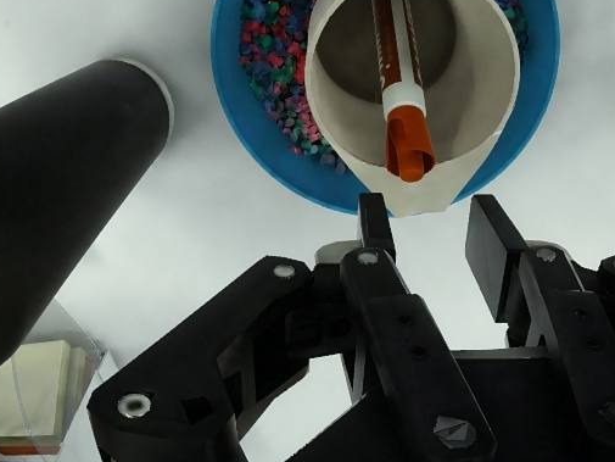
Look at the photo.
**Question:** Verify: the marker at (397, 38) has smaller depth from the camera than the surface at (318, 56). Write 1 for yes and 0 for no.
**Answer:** 1

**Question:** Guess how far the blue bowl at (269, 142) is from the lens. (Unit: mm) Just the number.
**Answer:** 300

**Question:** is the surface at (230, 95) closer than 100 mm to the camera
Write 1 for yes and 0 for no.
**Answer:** 0

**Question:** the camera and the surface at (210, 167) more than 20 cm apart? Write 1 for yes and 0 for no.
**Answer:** 1

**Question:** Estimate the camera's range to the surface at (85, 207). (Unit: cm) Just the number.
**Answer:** 20.3

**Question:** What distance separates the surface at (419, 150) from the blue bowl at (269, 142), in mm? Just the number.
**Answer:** 111

